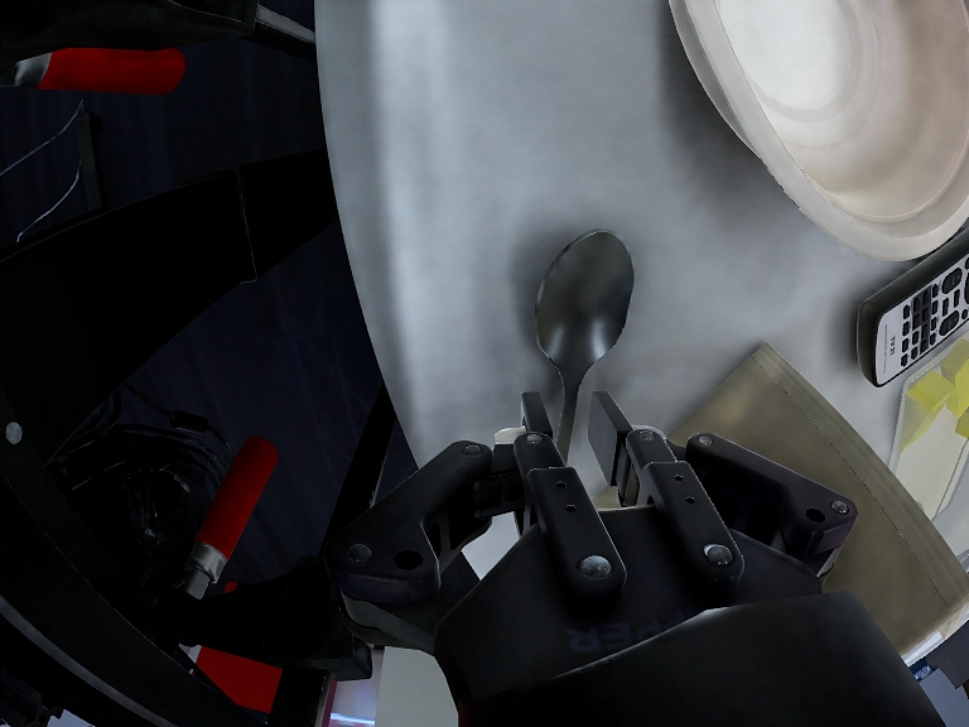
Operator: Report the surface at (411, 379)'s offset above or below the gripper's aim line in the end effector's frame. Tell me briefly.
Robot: Go 1.0 cm up.
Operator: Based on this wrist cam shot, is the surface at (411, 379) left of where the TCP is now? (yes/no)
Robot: Yes.
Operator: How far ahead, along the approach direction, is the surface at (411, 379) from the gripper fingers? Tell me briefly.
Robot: 1.1 cm more.
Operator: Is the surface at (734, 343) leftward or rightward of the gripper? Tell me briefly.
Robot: It's right for the surface at (734, 343).
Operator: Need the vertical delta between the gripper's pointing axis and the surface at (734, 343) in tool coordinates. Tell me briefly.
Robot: That's 2.7 cm up, gripper frame.
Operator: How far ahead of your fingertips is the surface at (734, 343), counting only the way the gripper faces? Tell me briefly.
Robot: Approximately 0.7 cm.
